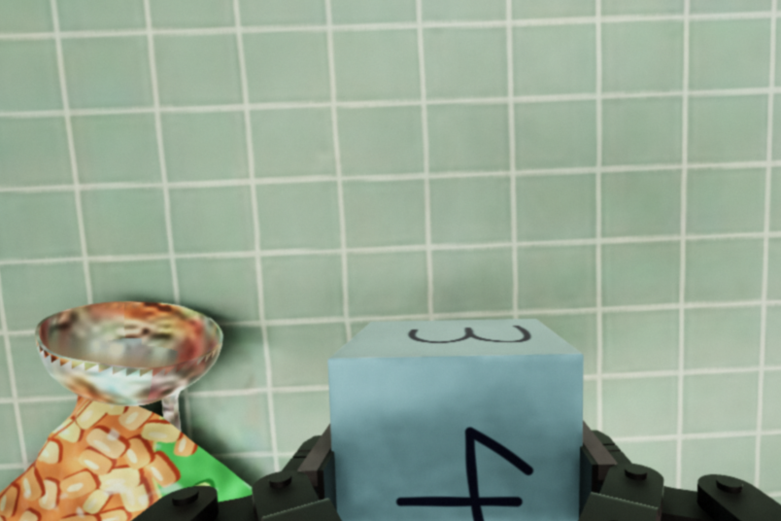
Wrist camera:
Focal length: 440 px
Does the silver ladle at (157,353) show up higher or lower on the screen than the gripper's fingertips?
Higher.
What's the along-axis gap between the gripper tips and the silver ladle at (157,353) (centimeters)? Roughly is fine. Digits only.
10
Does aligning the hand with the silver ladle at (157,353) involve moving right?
No.
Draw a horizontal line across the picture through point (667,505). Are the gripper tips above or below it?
Above.
